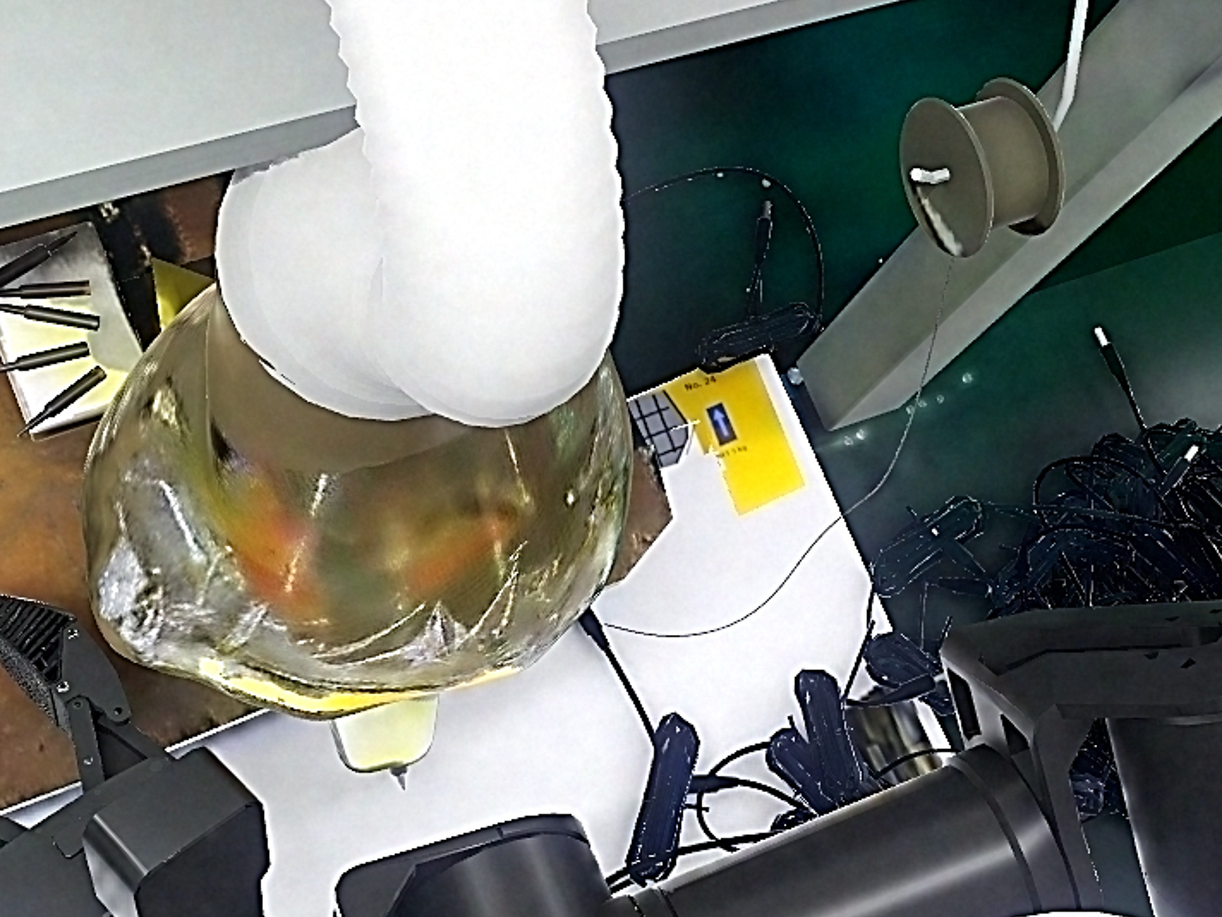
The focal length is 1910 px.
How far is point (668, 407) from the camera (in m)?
1.00
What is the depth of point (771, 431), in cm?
101.1
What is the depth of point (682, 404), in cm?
100.3
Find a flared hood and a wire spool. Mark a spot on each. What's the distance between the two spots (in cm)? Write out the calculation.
Flared hood: at (498, 550), depth ≈ 63.9 cm
Wire spool: at (998, 174), depth ≈ 61.2 cm
Gap across the image ≈ 20.3 cm
Depth gap = 63.9 − 61.2 = 2.7 cm
Total distance = √(gap across the image² + depth gap²) = √(20.3² + 2.7²) = 20.5 cm
